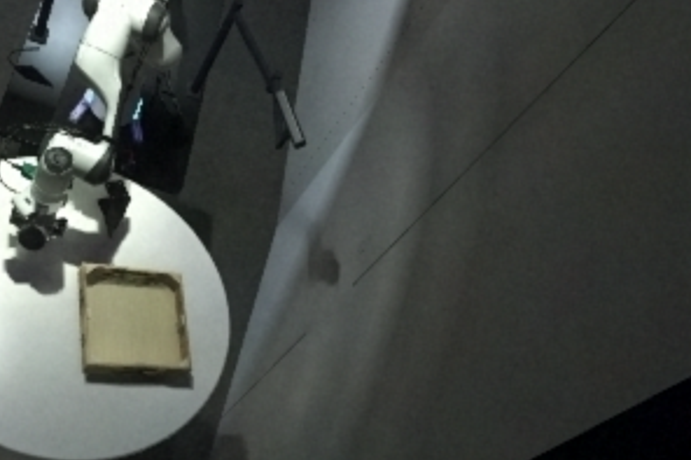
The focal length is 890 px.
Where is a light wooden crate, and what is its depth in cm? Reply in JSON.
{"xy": [145, 300], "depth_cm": 246.0}
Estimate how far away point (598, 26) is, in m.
1.866
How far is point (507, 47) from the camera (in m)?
2.322
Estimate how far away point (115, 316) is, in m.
2.397
